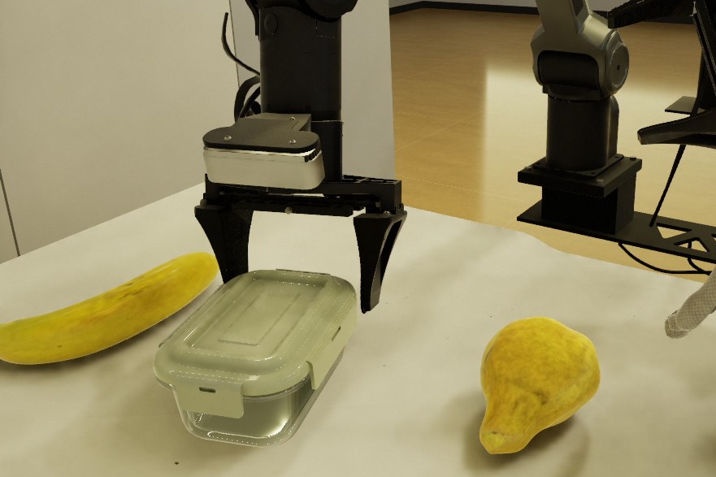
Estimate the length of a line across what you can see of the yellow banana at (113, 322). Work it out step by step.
Physical size ≈ 3.9 cm
Edge pixels: (102, 293), (120, 341)
Apparent size = √((120 - 102)² + (341 - 293)²) = 51 px
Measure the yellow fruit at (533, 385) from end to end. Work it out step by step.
Physical size ≈ 7.1 cm
Edge pixels: (481, 385), (598, 386)
Apparent size = √((598 - 481)² + (386 - 385)²) = 117 px
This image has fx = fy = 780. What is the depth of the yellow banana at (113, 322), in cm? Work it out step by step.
Distance from the camera = focal length · physical size / apparent size = 780 · 3.9 / 51 = 59.6 cm
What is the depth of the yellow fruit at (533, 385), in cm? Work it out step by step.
Distance from the camera = focal length · physical size / apparent size = 780 · 7.1 / 117 = 47.3 cm
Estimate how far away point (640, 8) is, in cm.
64.1
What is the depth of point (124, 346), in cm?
59.2
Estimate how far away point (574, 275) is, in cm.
68.6
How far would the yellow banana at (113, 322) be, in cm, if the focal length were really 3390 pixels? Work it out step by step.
Distance from the camera = focal length · physical size / apparent size = 3390 · 3.9 / 51 = 259.2 cm
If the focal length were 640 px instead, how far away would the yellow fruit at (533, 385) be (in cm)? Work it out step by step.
Distance from the camera = focal length · physical size / apparent size = 640 · 7.1 / 117 = 38.8 cm
